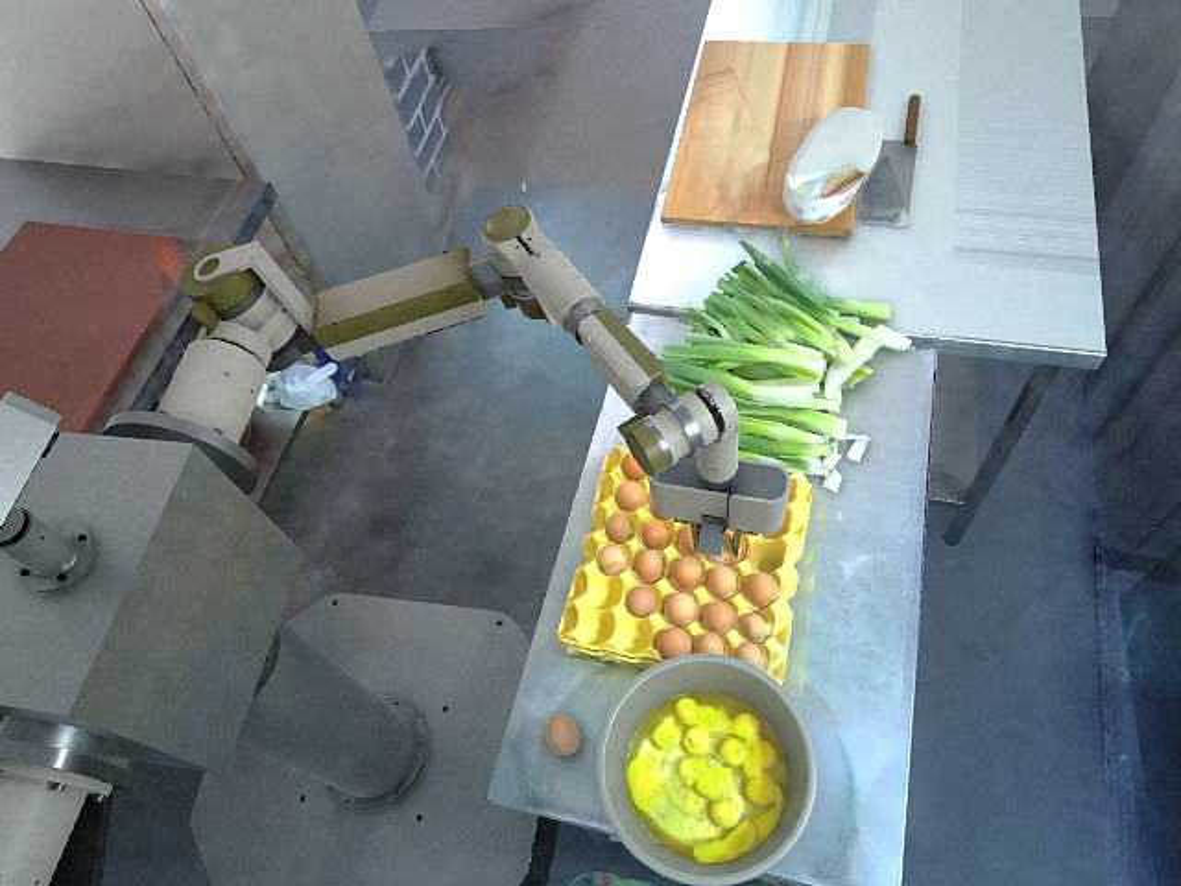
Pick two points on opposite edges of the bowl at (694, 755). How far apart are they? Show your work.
Actual size ~ 25.1 cm
Opposite edges: (596, 769), (817, 769)
Apparent size = 817 - 596 = 221 px
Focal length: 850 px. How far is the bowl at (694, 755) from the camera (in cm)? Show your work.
Distance = focal length * actual size / apparent size = 850 * 25.1 / 221 = 96.5 cm
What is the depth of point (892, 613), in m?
1.124
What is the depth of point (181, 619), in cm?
84.5
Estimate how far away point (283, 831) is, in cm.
147.9
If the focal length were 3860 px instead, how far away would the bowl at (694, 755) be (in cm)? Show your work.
Distance = focal length * actual size / apparent size = 3860 * 25.1 / 221 = 438.4 cm
